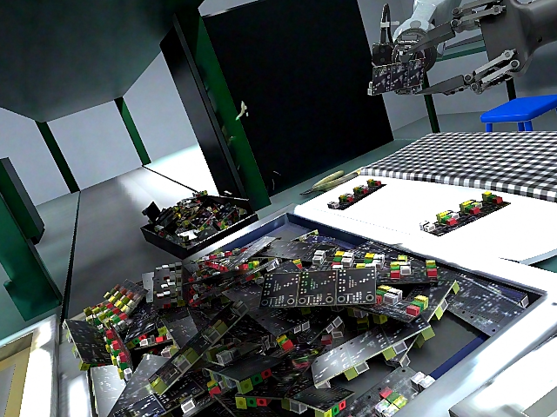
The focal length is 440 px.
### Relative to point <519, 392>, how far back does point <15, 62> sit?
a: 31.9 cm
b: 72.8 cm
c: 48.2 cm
c: 48.2 cm

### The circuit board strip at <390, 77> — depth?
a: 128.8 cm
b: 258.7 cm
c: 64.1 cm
c: 64.1 cm

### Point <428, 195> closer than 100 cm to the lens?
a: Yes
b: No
a: Yes

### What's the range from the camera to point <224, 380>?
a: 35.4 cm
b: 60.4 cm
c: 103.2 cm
a: 35.4 cm

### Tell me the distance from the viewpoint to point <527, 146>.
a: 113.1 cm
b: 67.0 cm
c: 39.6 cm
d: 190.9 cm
b: 67.0 cm

